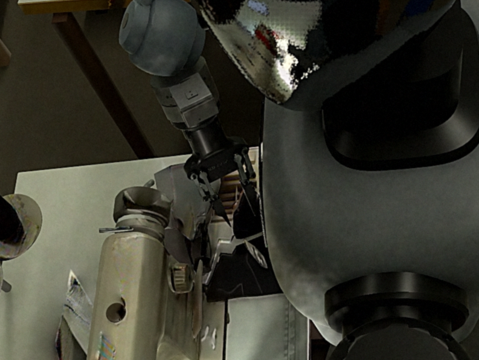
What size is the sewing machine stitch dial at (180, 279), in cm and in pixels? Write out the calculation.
Real size ≈ 4.1 cm
Opposite edges: (180, 263), (180, 293)
Apparent size = 293 − 263 = 30 px
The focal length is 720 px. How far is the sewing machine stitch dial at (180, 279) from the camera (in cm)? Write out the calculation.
Distance from the camera = focal length × real size / apparent size = 720 × 4.1 / 30 = 98.4 cm
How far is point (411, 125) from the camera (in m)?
0.48
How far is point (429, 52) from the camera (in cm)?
44.5
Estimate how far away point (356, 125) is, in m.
0.49
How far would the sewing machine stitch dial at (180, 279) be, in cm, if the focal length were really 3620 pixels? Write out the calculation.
Distance from the camera = focal length × real size / apparent size = 3620 × 4.1 / 30 = 494.7 cm
